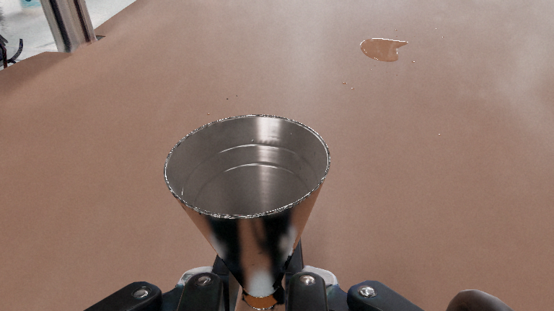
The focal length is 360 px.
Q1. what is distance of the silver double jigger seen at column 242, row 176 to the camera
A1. approx. 12.9 cm

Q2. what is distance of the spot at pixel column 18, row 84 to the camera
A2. approx. 41.0 cm

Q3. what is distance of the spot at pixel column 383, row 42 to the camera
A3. approx. 54.9 cm

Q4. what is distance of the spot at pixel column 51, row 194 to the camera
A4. approx. 28.2 cm

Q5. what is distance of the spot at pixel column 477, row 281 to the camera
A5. approx. 22.7 cm

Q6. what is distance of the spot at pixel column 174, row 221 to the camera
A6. approx. 26.2 cm

